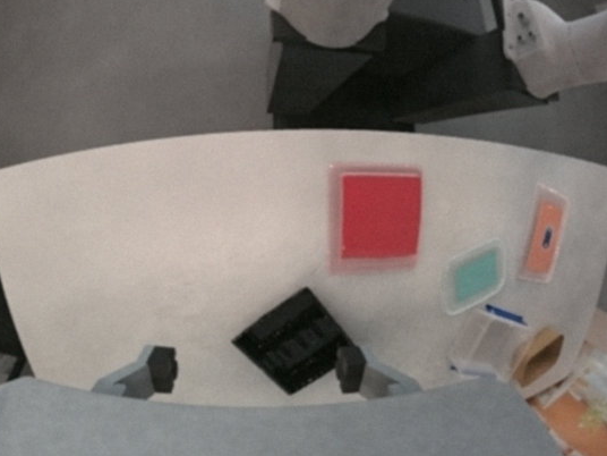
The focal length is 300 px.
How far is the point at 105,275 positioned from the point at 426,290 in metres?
0.552

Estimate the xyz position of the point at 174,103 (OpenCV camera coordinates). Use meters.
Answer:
(-0.483, -0.490, 1.036)

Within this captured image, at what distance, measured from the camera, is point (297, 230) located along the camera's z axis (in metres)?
0.451

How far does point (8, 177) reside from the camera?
0.347 meters

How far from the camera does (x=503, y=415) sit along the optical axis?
0.075 meters

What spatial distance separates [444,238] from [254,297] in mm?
339

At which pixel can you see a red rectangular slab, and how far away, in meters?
(365, 238), 0.442 meters

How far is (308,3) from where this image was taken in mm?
308

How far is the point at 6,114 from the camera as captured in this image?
2.853 feet

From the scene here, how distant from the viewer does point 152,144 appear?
0.391 meters

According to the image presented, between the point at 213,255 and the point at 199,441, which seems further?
the point at 213,255

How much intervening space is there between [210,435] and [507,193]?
622 mm

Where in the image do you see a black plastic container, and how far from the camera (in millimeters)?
(308, 338), 464 millimeters

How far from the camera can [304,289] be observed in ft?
1.413

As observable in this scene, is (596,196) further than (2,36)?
No

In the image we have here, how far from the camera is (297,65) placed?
476 millimetres

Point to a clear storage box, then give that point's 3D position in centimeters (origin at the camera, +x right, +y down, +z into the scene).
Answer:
(475, 345), at (33.0, 21.1, 48.2)

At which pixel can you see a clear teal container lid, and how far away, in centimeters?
(461, 280), 51.1 centimeters

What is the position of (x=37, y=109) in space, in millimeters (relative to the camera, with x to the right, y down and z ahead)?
(-1159, -561, 911)

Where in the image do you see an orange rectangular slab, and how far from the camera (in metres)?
(533,247), 0.526 metres

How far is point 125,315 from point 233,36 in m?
1.081

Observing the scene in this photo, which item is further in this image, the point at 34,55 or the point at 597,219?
the point at 34,55
